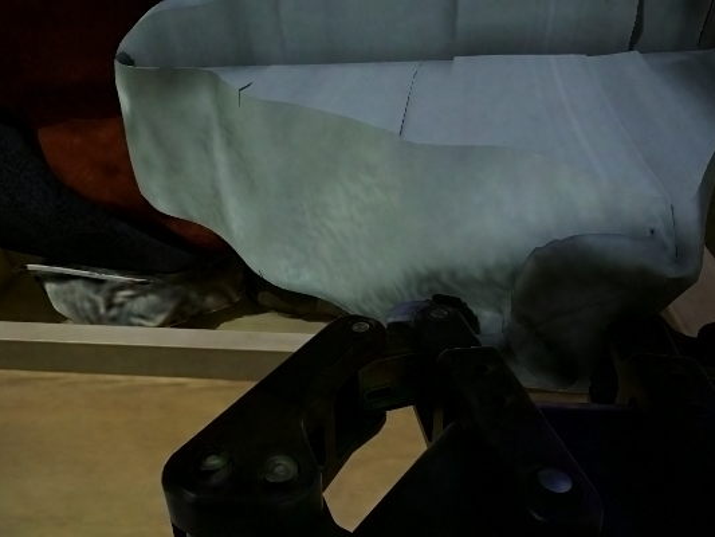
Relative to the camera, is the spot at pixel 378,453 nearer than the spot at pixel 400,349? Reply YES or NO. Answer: NO
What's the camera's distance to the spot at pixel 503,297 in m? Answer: 0.125 m from the camera.
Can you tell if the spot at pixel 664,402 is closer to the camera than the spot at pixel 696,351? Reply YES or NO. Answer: YES
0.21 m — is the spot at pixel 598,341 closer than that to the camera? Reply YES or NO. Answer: YES
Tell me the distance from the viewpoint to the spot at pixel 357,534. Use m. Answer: Estimated at 0.068 m.
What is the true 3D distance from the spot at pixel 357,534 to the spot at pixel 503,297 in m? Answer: About 0.073 m apart.
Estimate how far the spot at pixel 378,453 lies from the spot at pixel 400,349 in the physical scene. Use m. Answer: Just about 0.166 m.
